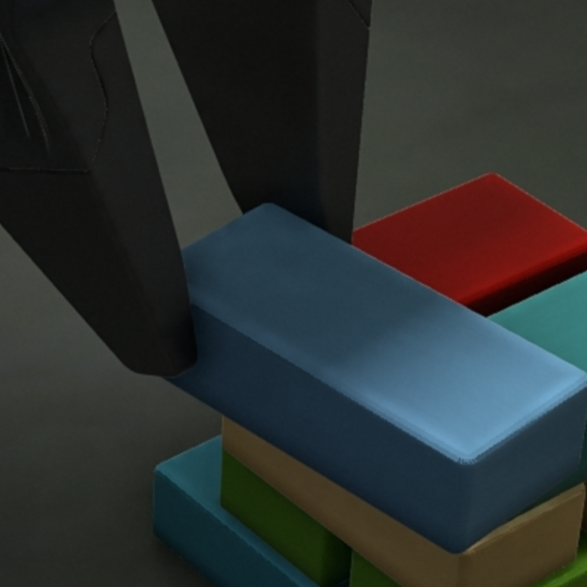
- distance camera to the light blue block seen at x=275, y=342: 0.33 m
- the spot at pixel x=197, y=278 depth from viewpoint: 0.34 m
- nearest pick (the spot at pixel x=459, y=286, the spot at pixel x=146, y=262): the spot at pixel x=146, y=262
- depth order the spot at pixel x=136, y=406 vs the spot at pixel x=321, y=181 - farther: the spot at pixel x=136, y=406
- Distance (the spot at pixel x=136, y=406, the light blue block seen at x=275, y=342): 0.16 m
